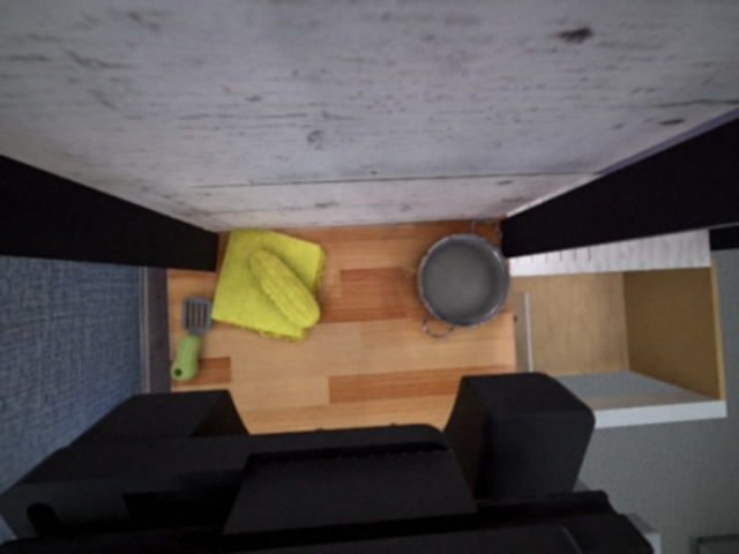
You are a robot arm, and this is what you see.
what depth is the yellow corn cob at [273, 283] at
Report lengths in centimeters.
Approx. 23.6cm.
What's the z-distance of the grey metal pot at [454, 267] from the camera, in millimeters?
Approx. 281mm.
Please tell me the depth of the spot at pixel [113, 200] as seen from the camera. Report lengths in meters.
Approx. 0.148m.
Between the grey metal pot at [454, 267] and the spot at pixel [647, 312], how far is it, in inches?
Approx. 15.1in.
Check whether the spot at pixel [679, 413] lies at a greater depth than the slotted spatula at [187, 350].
Yes.
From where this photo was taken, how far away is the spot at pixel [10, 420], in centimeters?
Approx. 16.2cm.
